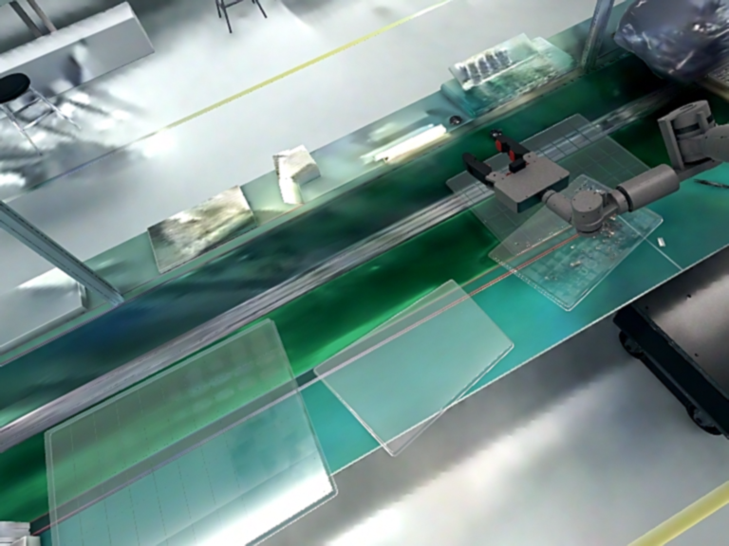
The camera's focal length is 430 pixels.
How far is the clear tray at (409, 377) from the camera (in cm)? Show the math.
Actual size ≈ 45.9 cm
Edges: (353, 414), (474, 301)
Apparent size = √((474 - 353)² + (414 - 301)²) = 166 px
Distance from the camera = focal length · actual size / apparent size = 430 · 45.9 / 166 = 118.9 cm
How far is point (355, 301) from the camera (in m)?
1.32
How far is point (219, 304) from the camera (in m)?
1.40
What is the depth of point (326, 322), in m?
1.30
